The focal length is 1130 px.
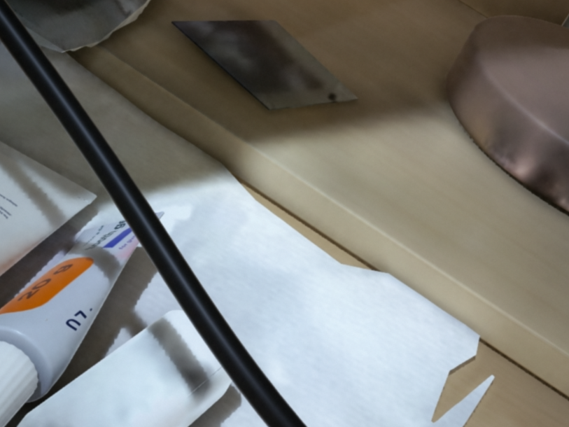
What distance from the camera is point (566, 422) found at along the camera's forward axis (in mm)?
352

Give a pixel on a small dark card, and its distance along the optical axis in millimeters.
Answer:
(276,57), 426 millimeters

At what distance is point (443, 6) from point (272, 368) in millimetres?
288

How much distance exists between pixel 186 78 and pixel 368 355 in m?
0.12

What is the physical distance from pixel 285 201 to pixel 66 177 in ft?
0.24

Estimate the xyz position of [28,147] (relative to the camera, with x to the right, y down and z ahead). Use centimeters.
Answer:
(-7.7, -2.0, 34.3)

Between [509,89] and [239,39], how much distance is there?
0.10 m

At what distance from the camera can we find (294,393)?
30.8 centimetres

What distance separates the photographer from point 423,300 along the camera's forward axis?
36.4 centimetres

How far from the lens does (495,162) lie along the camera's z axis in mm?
438

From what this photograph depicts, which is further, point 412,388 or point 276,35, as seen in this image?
point 276,35

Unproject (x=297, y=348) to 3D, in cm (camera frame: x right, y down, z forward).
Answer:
(0.4, 3.8, 32.3)

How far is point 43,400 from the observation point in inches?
10.63

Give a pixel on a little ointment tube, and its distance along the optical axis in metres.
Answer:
[47, 337], 0.257 metres

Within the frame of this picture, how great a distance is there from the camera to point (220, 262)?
0.34 metres

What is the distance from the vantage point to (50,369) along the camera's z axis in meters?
0.26

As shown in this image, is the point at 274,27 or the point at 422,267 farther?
the point at 274,27

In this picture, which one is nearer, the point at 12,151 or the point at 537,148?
the point at 12,151

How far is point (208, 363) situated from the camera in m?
0.27
